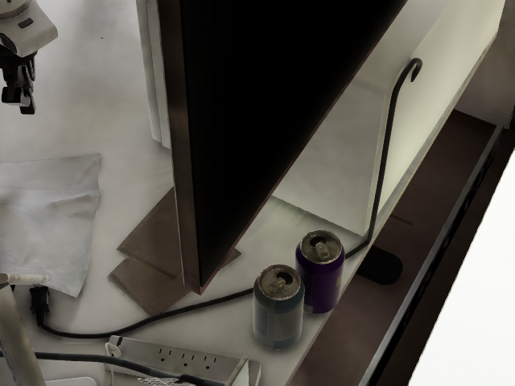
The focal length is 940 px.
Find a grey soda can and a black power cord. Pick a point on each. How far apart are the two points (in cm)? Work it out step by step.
Grey soda can: at (269, 330), depth ≈ 123.3 cm
Black power cord: at (42, 305), depth ≈ 129.6 cm
Difference in the image plane ≈ 31.2 cm
Depth difference = 129.6 - 123.3 = 6.3 cm
Straight-line distance = sqrt(difference in the image plane^2 + depth difference^2) = sqrt(31.2^2 + 6.3^2) = 31.8 cm
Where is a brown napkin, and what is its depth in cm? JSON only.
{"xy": [150, 298], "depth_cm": 132.4}
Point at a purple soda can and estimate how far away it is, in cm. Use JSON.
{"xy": [322, 247], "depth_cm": 123.9}
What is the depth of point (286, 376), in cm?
125.0
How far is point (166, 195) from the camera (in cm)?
144.2
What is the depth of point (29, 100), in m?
1.411
